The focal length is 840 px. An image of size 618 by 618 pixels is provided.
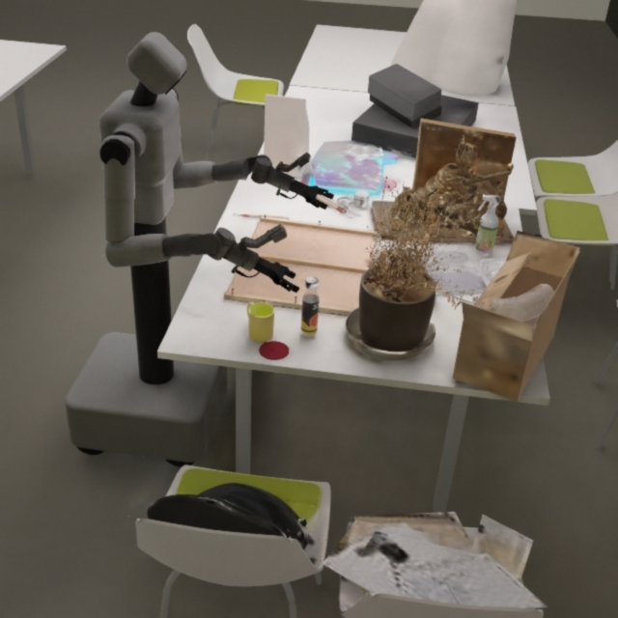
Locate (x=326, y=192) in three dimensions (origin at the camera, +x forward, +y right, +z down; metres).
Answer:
(2.946, 0.063, -0.409)

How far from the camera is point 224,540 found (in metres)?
1.849

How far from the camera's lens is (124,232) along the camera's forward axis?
2.451 m

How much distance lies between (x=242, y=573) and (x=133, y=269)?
123.0 centimetres

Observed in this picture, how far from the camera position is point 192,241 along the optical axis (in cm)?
236.0

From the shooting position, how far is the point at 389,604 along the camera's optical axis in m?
1.764

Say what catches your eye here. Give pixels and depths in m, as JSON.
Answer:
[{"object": "dark plant pot", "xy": [386, 296], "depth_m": 2.459}, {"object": "brown cardboard box", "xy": [508, 355], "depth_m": 2.325}, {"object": "chair", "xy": [186, 549], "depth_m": 1.946}]

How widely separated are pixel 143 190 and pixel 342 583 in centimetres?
133.1

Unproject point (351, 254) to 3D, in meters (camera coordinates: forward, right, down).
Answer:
(3.022, 0.151, -0.197)

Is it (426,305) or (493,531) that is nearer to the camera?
(493,531)

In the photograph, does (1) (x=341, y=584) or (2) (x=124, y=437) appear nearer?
(1) (x=341, y=584)

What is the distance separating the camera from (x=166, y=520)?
2047 millimetres

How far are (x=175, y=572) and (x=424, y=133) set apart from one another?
1795 mm

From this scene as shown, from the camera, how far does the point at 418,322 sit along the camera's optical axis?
2461mm

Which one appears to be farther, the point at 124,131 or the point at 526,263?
the point at 526,263

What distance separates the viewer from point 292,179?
290.7 centimetres

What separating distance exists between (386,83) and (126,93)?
1640 mm

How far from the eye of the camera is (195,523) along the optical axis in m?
2.005
